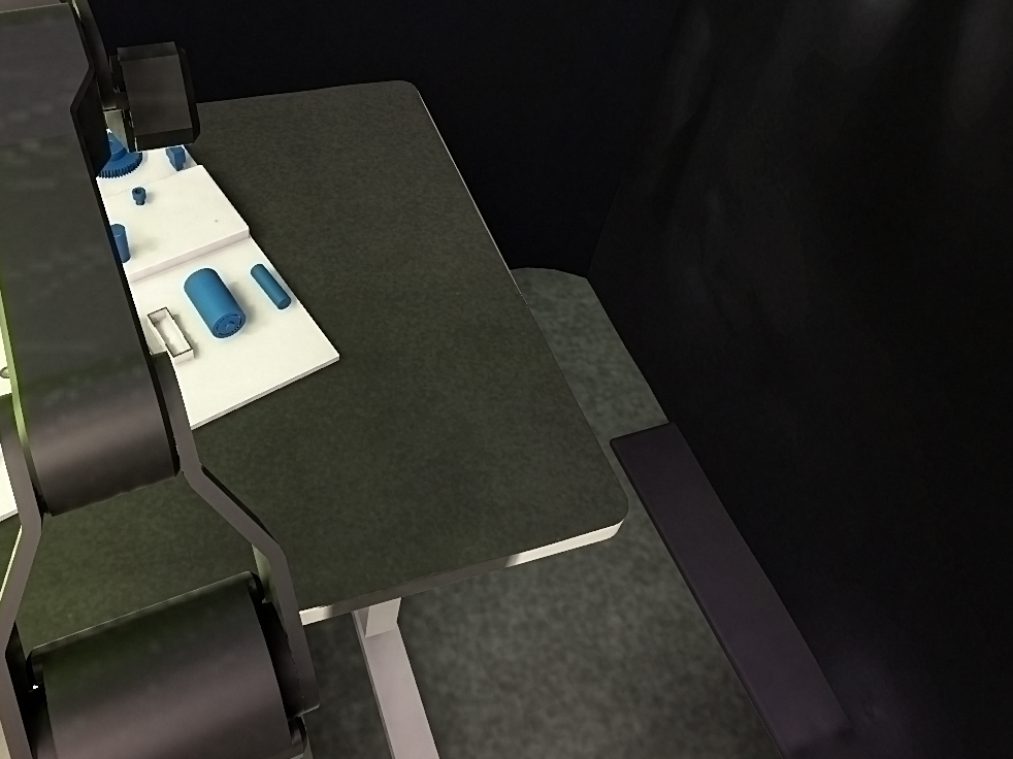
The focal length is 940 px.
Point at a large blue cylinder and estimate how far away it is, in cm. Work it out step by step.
Pixel: (216, 301)
Opposite edges: (194, 272), (235, 333)
Size in the image = sqrt((235 - 194)^2 + (333 - 272)^2) = 73 px
Actual size: about 6.6 cm
Depth = focal length * actual size / size in the image = 940 * 6.6 / 73 = 85.0 cm
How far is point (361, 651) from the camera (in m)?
1.515
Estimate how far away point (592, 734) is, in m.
1.465
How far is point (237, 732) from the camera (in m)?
0.261
